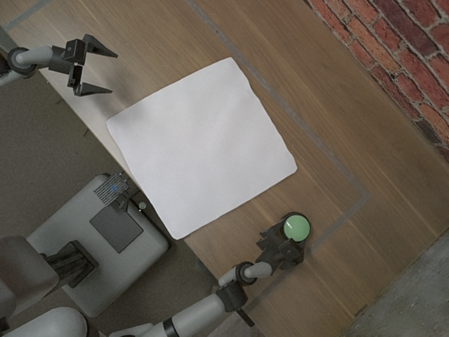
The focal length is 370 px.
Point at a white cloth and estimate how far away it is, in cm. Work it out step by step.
Pixel: (223, 140)
Edges: (138, 183), (264, 109)
Size in the image = √((264 − 138)² + (183 − 109)²) = 146 px
Actual size ≈ 41.8 cm
Depth = focal length × actual size ÷ size in the image = 370 × 41.8 ÷ 146 = 105.9 cm
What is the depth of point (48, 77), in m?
1.058
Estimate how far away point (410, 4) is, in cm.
83.3
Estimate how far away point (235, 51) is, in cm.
110.5
